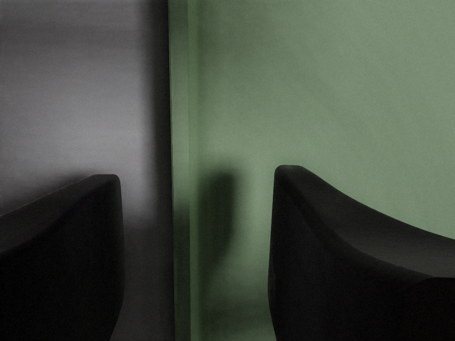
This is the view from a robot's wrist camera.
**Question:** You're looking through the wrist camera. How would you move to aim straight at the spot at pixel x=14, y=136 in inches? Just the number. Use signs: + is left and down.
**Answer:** +1.5, -0.4

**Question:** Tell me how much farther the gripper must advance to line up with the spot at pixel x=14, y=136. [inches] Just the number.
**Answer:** 0.5

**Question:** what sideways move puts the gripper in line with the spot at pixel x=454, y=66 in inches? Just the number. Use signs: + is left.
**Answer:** -2.4

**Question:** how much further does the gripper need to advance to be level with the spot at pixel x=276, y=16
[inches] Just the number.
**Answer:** 1.0

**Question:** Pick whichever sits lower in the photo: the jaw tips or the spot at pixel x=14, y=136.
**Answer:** the jaw tips

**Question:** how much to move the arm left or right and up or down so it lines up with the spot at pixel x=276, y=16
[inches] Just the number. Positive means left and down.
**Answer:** -0.6, -1.4

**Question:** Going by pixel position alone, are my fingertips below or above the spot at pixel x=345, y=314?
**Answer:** above

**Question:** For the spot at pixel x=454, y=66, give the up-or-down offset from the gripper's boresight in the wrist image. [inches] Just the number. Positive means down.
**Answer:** -0.9

